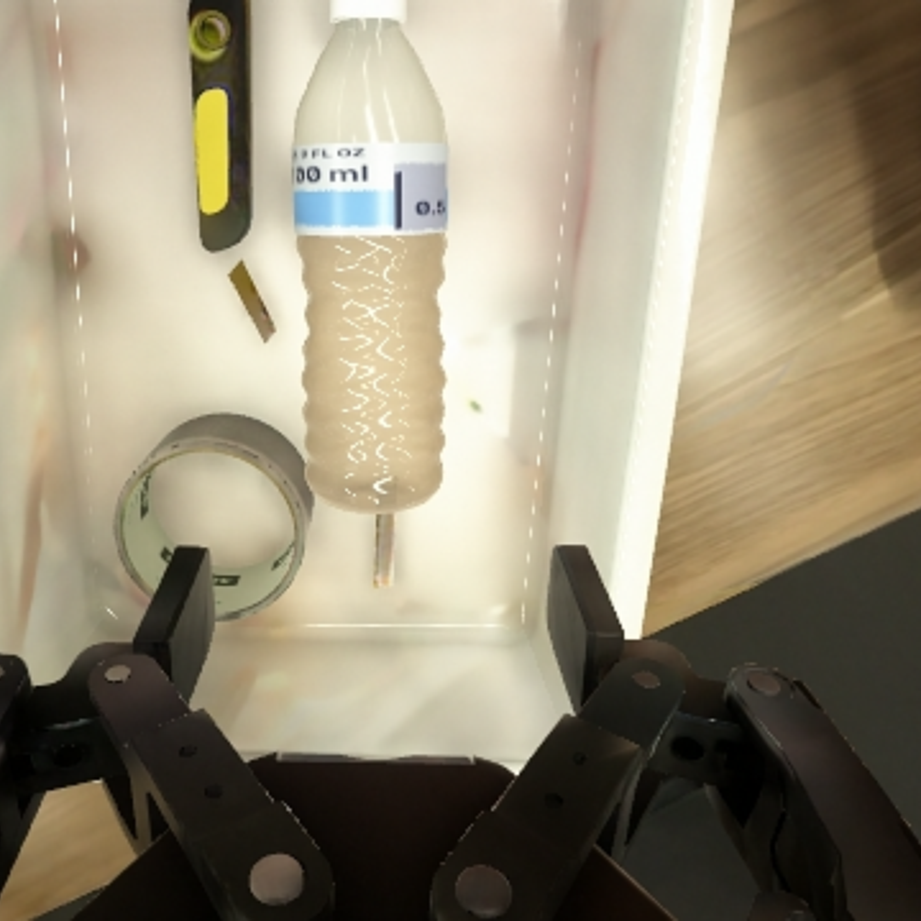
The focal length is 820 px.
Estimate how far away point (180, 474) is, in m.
0.398
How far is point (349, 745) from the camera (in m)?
0.349
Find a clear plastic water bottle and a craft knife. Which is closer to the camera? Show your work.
Clear plastic water bottle: at (367, 154), depth ≈ 29.3 cm
Craft knife: at (223, 198), depth ≈ 34.1 cm
Comparison: 29.3 < 34.1
Closer: clear plastic water bottle
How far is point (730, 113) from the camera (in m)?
0.347
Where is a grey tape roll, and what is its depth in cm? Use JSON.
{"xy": [272, 582], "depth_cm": 37.5}
